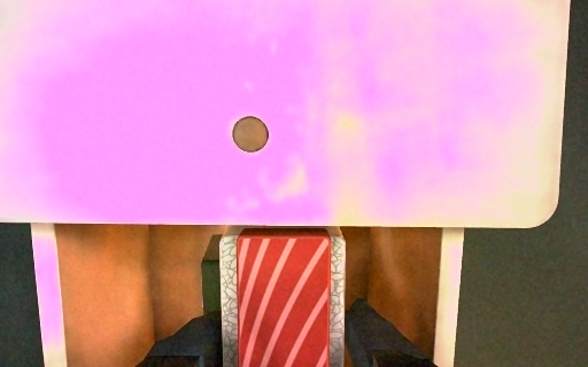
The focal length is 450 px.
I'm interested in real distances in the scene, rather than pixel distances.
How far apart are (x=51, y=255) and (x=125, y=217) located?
2.8 centimetres

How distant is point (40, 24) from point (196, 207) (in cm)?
5.4

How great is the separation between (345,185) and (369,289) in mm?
117

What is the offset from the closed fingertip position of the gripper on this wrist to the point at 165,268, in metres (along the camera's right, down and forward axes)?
(-0.056, -0.004, 0.060)

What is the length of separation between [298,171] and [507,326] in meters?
0.179

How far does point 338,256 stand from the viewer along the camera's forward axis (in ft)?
0.419

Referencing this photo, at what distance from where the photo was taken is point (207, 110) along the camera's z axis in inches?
4.14

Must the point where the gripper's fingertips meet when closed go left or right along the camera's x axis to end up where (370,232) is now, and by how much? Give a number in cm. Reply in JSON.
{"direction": "right", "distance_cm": 3.9}

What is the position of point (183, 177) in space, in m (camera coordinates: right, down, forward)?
(-0.026, -0.001, 0.106)

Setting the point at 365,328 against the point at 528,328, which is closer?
the point at 365,328

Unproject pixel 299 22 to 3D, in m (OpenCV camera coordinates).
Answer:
(0.001, -0.038, 0.105)

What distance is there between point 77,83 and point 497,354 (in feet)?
0.747

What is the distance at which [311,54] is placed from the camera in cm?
10.6

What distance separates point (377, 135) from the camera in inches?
4.25

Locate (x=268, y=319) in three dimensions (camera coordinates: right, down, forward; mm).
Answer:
(-7, 36, 118)

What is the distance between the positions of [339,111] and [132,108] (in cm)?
4.8

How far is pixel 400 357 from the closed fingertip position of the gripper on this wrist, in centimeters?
4.5

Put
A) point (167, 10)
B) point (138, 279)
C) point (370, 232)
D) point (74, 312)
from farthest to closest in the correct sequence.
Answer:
point (370, 232)
point (138, 279)
point (74, 312)
point (167, 10)

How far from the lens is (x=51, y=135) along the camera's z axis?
4.08 inches

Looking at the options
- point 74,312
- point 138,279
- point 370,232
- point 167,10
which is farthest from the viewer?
point 370,232

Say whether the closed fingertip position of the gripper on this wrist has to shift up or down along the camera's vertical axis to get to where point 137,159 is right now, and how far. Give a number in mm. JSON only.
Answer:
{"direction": "up", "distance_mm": 48}

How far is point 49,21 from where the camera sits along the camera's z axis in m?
0.102

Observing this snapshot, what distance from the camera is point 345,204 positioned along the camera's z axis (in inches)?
4.28

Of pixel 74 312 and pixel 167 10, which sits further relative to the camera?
pixel 74 312

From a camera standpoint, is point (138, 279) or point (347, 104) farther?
point (138, 279)

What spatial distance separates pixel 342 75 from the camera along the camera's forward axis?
106mm

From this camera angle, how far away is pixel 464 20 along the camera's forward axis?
0.351 ft
